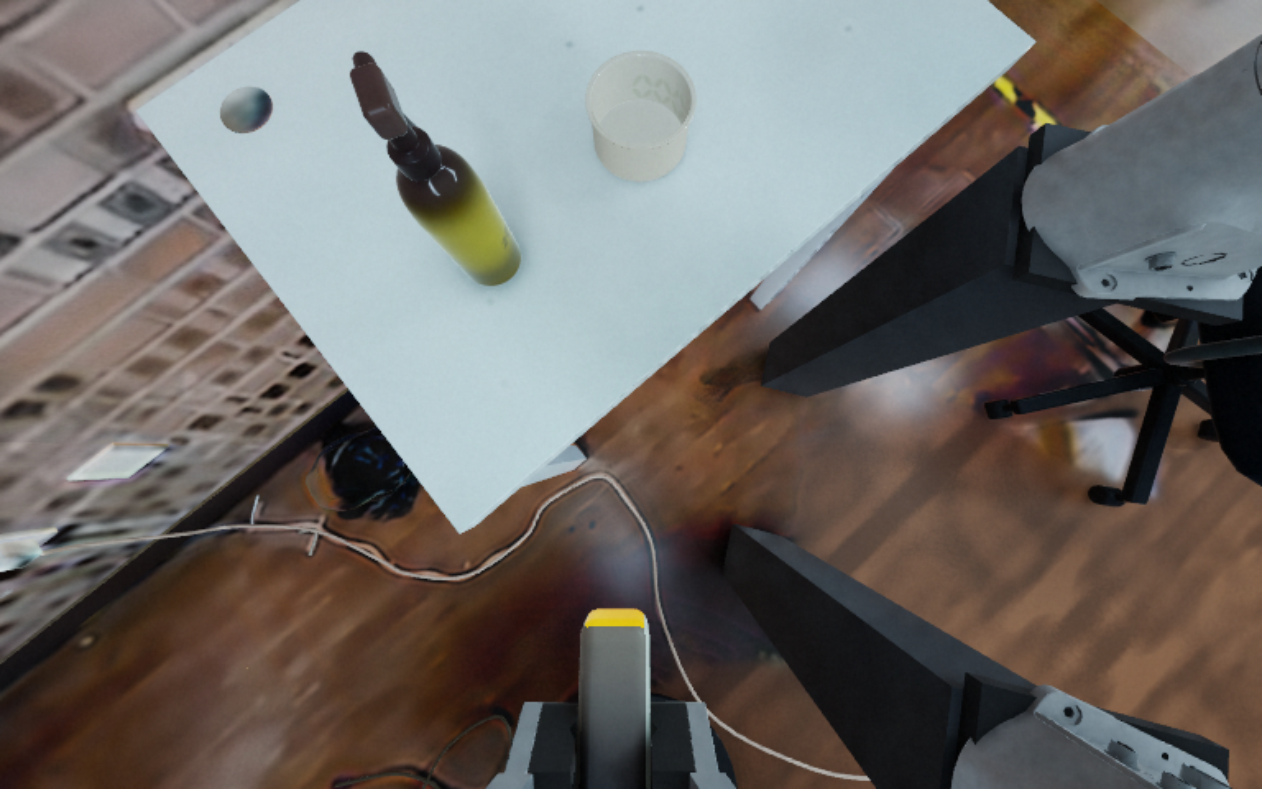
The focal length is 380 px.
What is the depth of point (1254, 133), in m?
0.261
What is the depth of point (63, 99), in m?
0.401
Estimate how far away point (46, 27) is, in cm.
36.4
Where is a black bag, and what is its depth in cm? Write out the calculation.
Pixel: (336, 469)
Opposite edges: (339, 439), (370, 501)
Span in the image = √((370 - 339)² + (501 - 439)²) = 69 px
True span ≈ 19.9 cm
Distance from the camera = focal length × true span / span in the image = 380 × 19.9 / 69 = 109.6 cm
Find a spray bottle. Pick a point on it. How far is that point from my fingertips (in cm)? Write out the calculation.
Where the fingertips would meet: at (615, 713), depth ≈ 10.4 cm
Spray bottle: at (441, 183), depth ≈ 26.7 cm
Forward = object depth - fingertip depth = 26.7 - 10.4 = 16.3 cm
Right of the fingertips ≈ -12.8 cm
Down from the fingertips ≈ -23.3 cm
Straight-line distance = √(forward² + right² + down²) = √(16.3² + (-12.8)² + (-23.3)²) = 31.2 cm
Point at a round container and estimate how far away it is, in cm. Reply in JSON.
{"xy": [640, 129], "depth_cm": 41.8}
